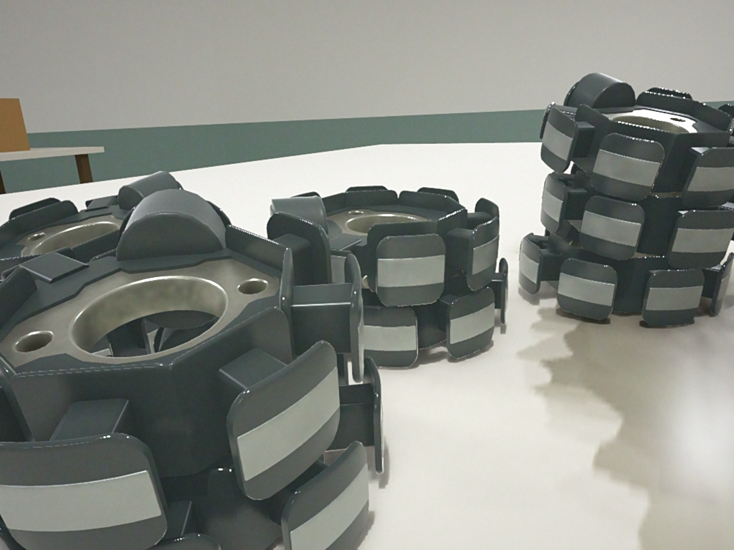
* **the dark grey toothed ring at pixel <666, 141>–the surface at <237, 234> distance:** 6.3 inches
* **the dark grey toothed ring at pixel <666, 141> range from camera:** 7.6 inches
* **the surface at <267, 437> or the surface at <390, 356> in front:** the surface at <267, 437>
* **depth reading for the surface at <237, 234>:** 4.9 inches
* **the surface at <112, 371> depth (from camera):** 3.1 inches
